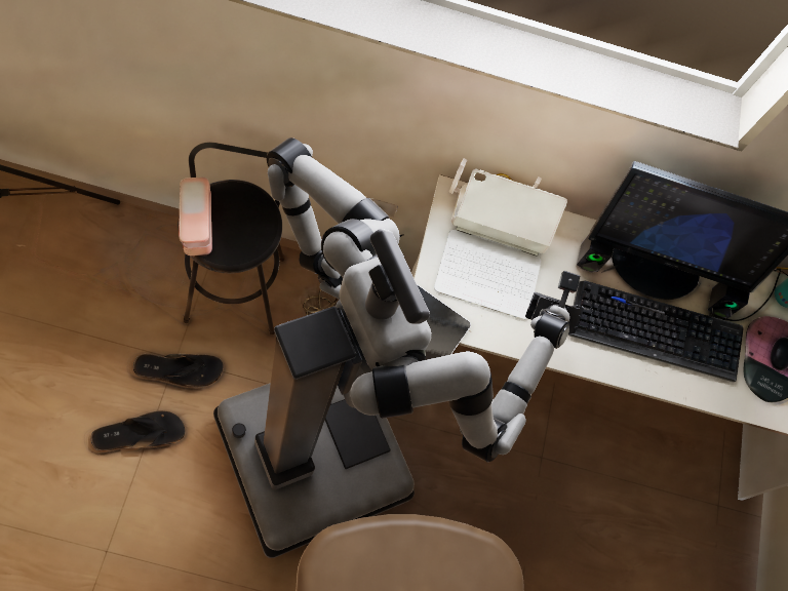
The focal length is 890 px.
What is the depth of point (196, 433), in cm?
279.9
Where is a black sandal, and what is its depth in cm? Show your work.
Pixel: (188, 373)
Edge pixels: (133, 367), (222, 372)
Size in pixels = sqrt((222 - 133)^2 + (372 - 367)^2) = 89 px
True size ≈ 27.7 cm
Distance from the camera = focal length * true size / size in pixels = 890 * 27.7 / 89 = 277.0 cm
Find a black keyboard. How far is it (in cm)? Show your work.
Pixel: (686, 328)
Edge pixels: (649, 358), (664, 303)
Size in pixels = sqrt((664 - 649)^2 + (358 - 303)^2) = 57 px
True size ≈ 15.3 cm
Distance from the camera = focal length * true size / size in pixels = 890 * 15.3 / 57 = 238.9 cm
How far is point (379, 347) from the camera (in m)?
1.624
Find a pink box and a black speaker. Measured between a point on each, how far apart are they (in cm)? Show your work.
Pink box: pixel (190, 236), depth ≈ 241.3 cm
Black speaker: pixel (725, 303), depth ≈ 232.1 cm
Offset across the image ≈ 143.1 cm
Depth offset = 241.3 - 232.1 = 9.2 cm
Distance = sqrt(offset across the image^2 + depth offset^2) = sqrt(143.1^2 + 9.2^2) = 143.4 cm
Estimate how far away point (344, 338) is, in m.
1.694
